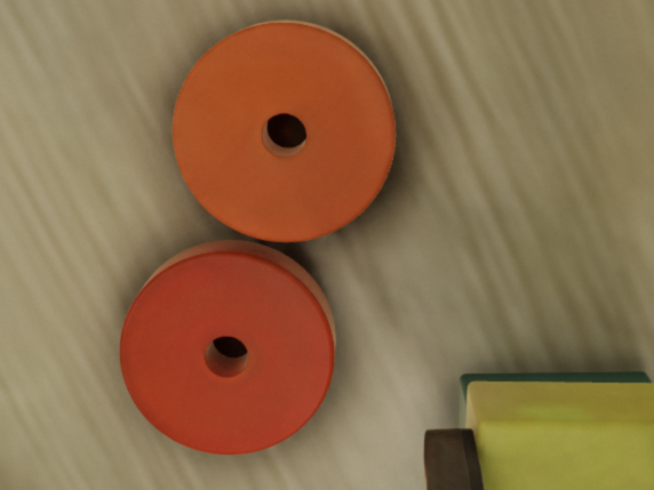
The spot at x=367, y=130 sits 18.1 cm from the camera.
A string stretched from the spot at x=52, y=106 to the orange circle near x=212, y=168 would measure 3.1 cm.
Relative to the camera, the red circle near x=258, y=302 sits at a depth of 18.8 cm.
The orange circle near x=212, y=168 has a depth from the camera of 18.3 cm.
